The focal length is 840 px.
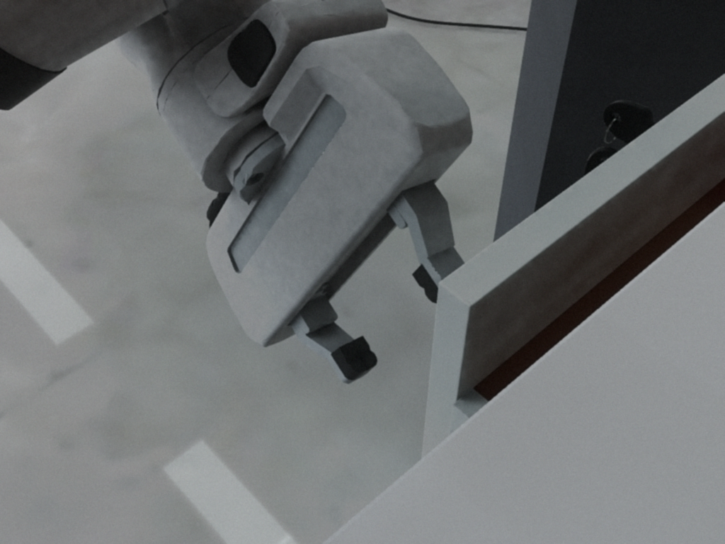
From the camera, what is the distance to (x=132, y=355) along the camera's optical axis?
41.99 inches

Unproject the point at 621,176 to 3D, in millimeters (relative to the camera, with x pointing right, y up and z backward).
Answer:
(103, 38, -335)

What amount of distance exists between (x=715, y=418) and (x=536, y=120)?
2.173ft

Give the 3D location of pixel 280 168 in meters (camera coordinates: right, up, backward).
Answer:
(-0.040, 0.051, -0.415)

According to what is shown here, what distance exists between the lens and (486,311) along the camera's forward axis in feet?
0.991

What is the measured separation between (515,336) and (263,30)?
6.66 inches

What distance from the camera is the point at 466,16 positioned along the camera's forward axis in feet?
5.239

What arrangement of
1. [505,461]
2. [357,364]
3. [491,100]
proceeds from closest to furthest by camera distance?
[505,461]
[357,364]
[491,100]

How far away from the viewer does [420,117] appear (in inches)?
13.40

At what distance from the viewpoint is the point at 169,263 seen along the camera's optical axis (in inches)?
46.17

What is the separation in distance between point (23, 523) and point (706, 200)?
2.610 ft

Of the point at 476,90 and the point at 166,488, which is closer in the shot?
the point at 166,488

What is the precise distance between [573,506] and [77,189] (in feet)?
4.074

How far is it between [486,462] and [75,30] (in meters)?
0.287

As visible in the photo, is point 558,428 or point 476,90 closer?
point 558,428

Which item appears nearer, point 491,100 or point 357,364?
point 357,364

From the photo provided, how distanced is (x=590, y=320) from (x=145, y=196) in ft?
3.836

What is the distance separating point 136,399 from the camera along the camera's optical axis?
40.24 inches

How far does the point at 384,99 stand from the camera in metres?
0.342

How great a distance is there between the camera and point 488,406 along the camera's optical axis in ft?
0.491

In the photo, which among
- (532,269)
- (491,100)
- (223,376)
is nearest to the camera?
(532,269)

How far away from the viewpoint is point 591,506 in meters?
0.136

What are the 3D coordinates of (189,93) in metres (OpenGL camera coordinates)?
(-0.084, 0.086, -0.407)
